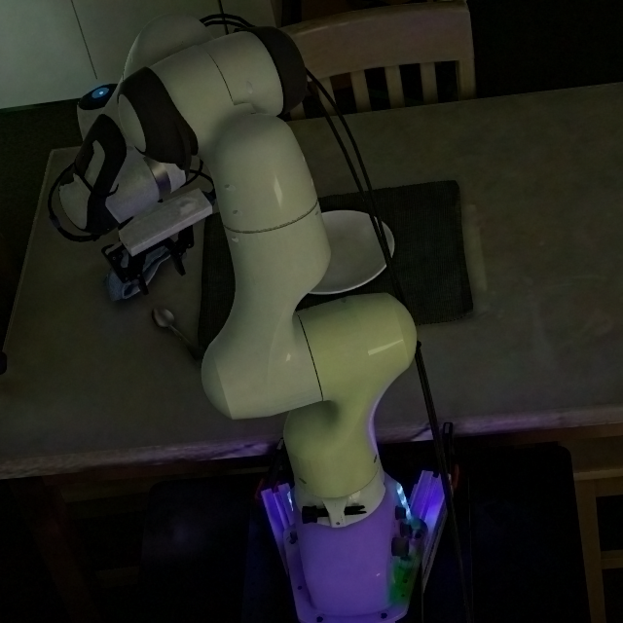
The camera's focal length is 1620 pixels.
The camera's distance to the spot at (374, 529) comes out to 2.0 metres.
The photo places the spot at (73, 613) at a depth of 2.7 metres.
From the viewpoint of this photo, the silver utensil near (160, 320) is 2.6 metres away.
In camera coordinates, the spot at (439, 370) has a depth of 2.4 metres.
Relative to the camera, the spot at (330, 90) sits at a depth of 2.9 metres.
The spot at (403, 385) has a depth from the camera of 2.4 metres.
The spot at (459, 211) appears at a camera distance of 2.6 metres.
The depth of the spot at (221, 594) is 2.2 metres.
